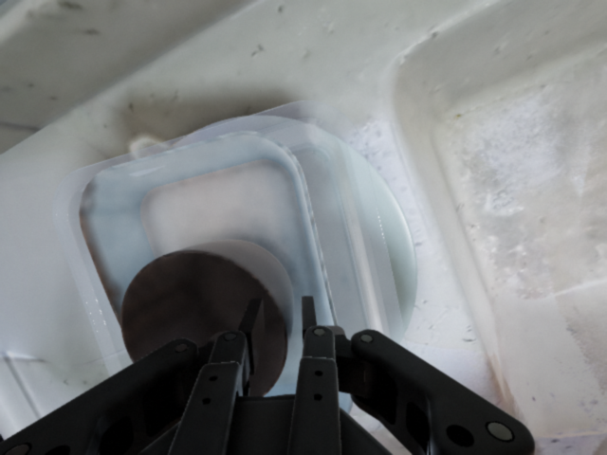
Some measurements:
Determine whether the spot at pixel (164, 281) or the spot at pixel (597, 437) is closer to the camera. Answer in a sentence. The spot at pixel (164, 281) is closer to the camera.
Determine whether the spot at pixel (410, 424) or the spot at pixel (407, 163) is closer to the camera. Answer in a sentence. The spot at pixel (410, 424) is closer to the camera.
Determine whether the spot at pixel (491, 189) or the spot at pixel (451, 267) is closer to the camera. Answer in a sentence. The spot at pixel (451, 267) is closer to the camera.
